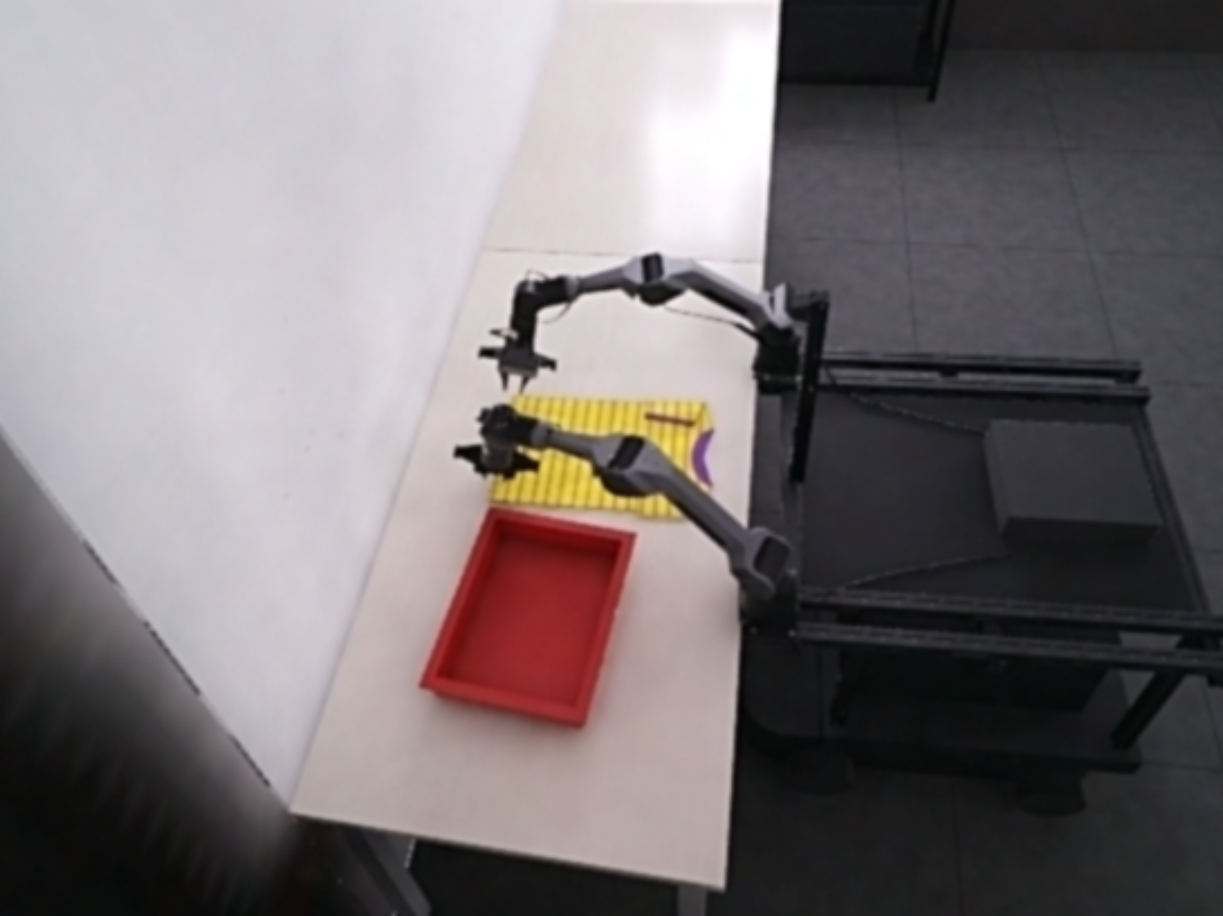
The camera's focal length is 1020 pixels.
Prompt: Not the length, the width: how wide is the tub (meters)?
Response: 0.29 metres

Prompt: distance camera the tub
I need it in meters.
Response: 1.80 metres

